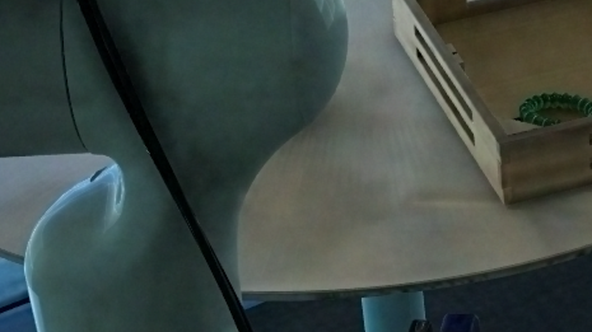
Between the spot at pixel (x=143, y=97) and the spot at pixel (x=369, y=158), the one that lies farther from the camera is the spot at pixel (x=369, y=158).
The depth of the spot at pixel (x=586, y=110) is 177 centimetres.
Looking at the spot at pixel (x=362, y=255) and the spot at pixel (x=152, y=73), the one further back is the spot at pixel (x=362, y=255).
The distance from the camera to the spot at pixel (x=80, y=124) comes out to 111 centimetres.
The spot at pixel (x=358, y=183) and the spot at pixel (x=586, y=110) are 19 centimetres apart.
The photo places the spot at pixel (x=358, y=183) at a depth of 174 centimetres.
